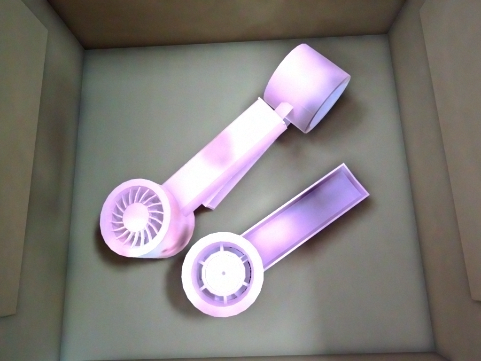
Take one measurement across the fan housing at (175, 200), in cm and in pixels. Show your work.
Actual size ≈ 15.5 cm
Opposite edges: (107, 244), (274, 139)
Apparent size = √((274 − 107)² + (244 − 139)²) = 197 px
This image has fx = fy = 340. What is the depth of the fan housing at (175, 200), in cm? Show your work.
Depth = focal length × actual size ÷ apparent size = 340 × 15.5 ÷ 197 = 26.8 cm
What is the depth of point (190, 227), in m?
0.289
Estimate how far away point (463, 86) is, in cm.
22.3
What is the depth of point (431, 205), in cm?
27.5
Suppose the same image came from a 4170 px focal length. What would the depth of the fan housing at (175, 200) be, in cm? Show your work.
Depth = focal length × actual size ÷ apparent size = 4170 × 15.5 ÷ 197 = 328.1 cm
